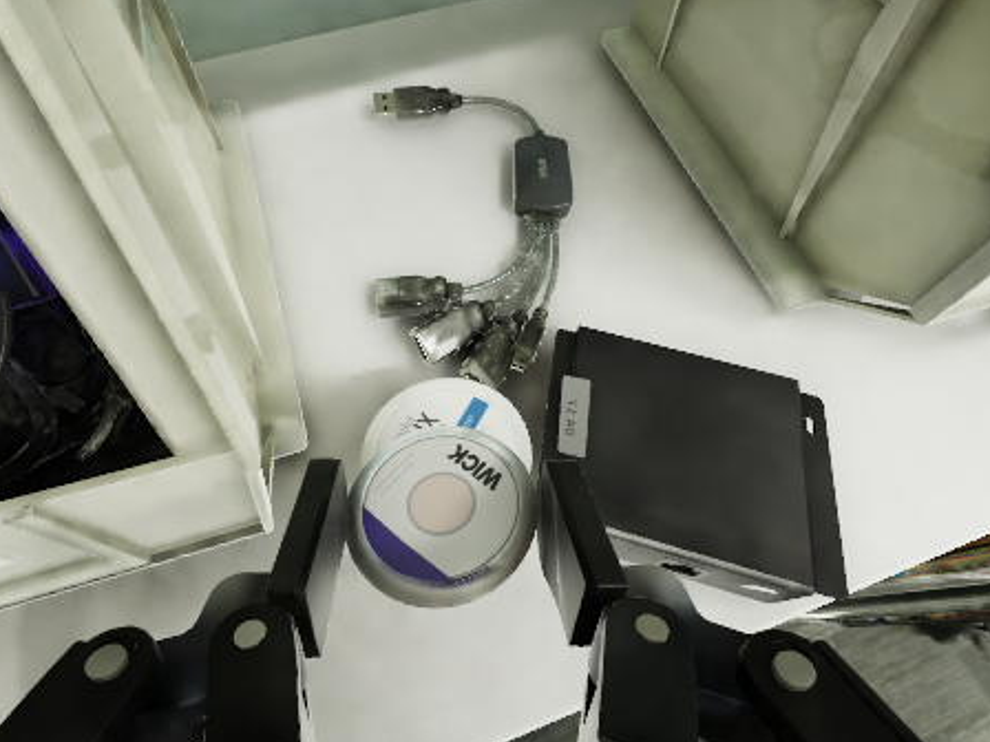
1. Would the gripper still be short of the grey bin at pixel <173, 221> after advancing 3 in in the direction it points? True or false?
False.
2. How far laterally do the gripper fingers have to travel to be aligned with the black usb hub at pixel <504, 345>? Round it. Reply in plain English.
1 in to the right, approximately.
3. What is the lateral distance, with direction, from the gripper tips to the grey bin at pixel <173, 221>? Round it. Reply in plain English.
Something like 3 in to the left.
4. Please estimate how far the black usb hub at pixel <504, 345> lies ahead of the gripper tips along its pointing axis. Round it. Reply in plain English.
Roughly 4 in.
